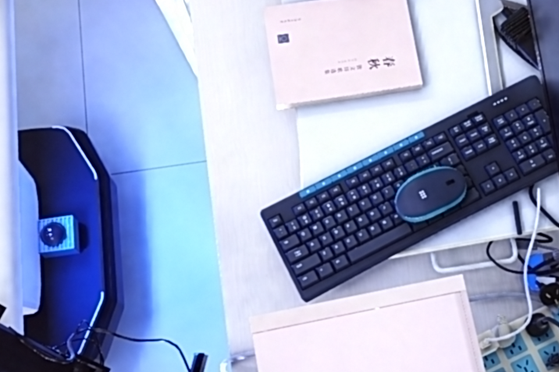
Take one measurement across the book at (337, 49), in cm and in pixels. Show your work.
True span ≈ 21.8 cm
Edge pixels: (270, 59), (413, 38)
Apparent span = sqrt((413 - 270)^2 + (59 - 38)^2) = 145 px
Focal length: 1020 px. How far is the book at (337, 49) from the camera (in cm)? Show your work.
Distance from the camera = focal length * true span / apparent span = 1020 * 21.8 / 145 = 153.4 cm
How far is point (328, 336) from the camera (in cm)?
97.3
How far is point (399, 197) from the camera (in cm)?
142.6
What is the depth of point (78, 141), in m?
2.222
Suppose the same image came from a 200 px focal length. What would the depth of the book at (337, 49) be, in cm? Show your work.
Distance from the camera = focal length * true span / apparent span = 200 * 21.8 / 145 = 30.1 cm
